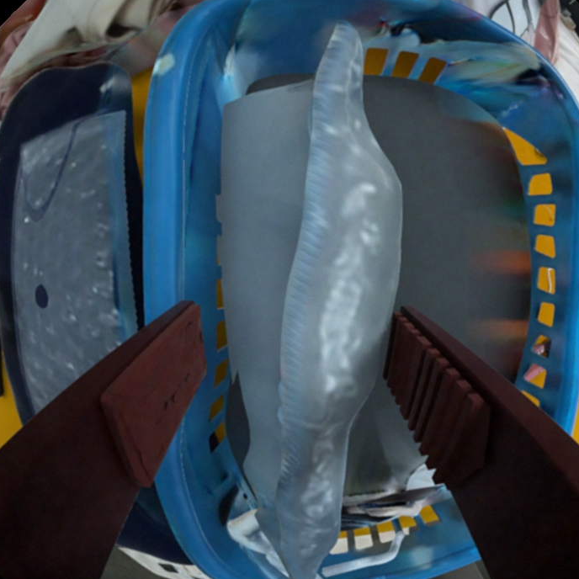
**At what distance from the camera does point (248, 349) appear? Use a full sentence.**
Point (248, 349) has a depth from the camera of 112 mm.

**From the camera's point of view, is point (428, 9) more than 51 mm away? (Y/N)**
Y

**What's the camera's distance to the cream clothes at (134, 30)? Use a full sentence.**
Relative to the camera, the cream clothes at (134, 30) sits at a depth of 108 mm.

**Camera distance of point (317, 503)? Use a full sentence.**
The z-distance from the camera to point (317, 503) is 62 mm.

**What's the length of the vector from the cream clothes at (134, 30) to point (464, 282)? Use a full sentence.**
A straight line from the cream clothes at (134, 30) to point (464, 282) would be 248 mm long.

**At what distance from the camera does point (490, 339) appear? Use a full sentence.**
Along the camera's viewing axis, point (490, 339) is 115 mm out.

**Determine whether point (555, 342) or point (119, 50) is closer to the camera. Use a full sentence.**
Between point (555, 342) and point (119, 50), the one more in the foreground is point (555, 342).

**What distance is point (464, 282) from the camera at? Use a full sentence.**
In this image, the depth of point (464, 282) is roughly 113 mm.

